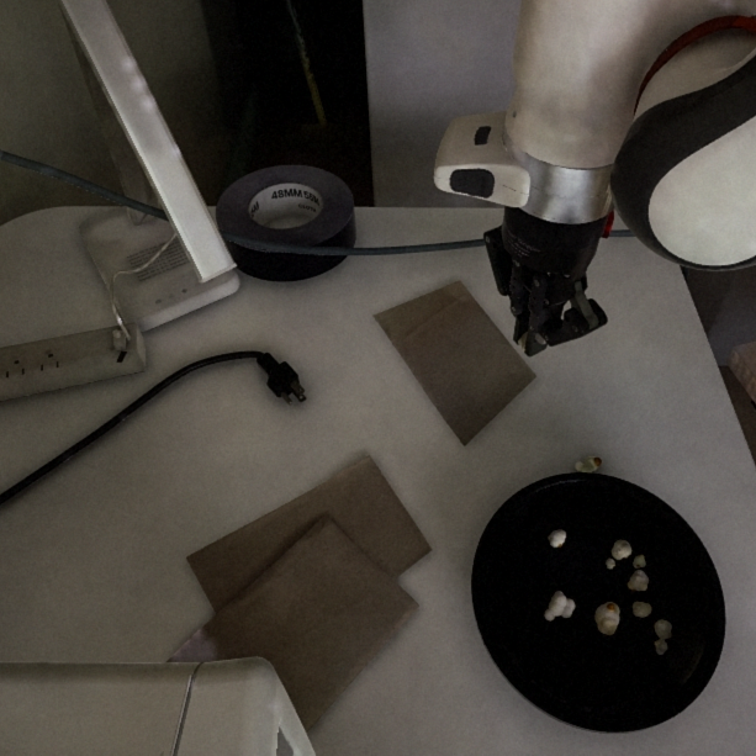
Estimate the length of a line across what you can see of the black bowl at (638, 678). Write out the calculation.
Physical span ≈ 18.0 cm
Opposite edges: (513, 688), (683, 518)
Span in pixels = √((683 − 513)² + (688 − 518)²) = 240 px
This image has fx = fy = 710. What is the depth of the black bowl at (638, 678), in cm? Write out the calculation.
Distance = focal length × physical span / span in pixels = 710 × 18.0 / 240 = 53.2 cm
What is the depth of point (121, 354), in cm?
65.7
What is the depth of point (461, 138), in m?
0.489
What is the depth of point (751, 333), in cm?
160.2
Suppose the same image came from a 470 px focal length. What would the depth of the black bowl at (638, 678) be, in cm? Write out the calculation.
Distance = focal length × physical span / span in pixels = 470 × 18.0 / 240 = 35.2 cm
